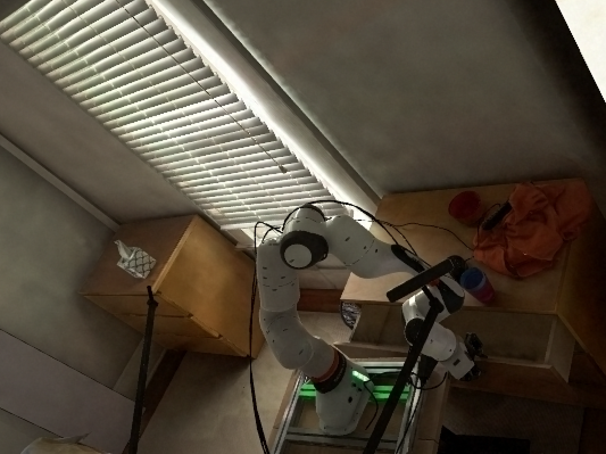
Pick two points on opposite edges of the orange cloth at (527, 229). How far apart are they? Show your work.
Real size: about 36.5 cm
Opposite edges: (491, 269), (572, 182)
Size in pixels = sqrt((572 - 491)^2 + (269 - 182)^2) = 119 px
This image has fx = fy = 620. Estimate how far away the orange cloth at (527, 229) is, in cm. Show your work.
Distance from the camera = focal length * real size / size in pixels = 620 * 36.5 / 119 = 190.2 cm
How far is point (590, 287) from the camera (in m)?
1.952
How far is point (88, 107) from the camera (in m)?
2.670
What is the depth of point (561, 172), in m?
2.027
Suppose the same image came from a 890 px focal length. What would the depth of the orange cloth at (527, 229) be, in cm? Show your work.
Distance from the camera = focal length * real size / size in pixels = 890 * 36.5 / 119 = 273.0 cm
